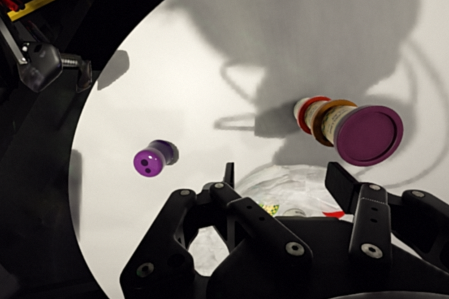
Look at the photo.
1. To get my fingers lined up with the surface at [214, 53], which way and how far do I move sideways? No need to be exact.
Approximately 7 centimetres to the left.
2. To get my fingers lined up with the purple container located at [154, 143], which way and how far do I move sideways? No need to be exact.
Approximately 17 centimetres to the left.
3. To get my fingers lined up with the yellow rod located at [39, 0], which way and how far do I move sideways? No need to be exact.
Approximately 25 centimetres to the left.
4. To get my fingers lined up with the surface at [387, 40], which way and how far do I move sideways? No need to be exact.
Approximately 17 centimetres to the right.
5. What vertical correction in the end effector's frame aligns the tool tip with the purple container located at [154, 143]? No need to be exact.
You'd move 3 centimetres down.
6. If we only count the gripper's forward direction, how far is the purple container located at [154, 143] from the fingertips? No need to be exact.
16 centimetres more.
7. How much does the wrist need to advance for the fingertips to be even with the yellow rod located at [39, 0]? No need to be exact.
12 centimetres more.
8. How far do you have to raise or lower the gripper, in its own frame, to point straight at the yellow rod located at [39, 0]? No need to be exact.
15 centimetres up relative to the gripper axis.
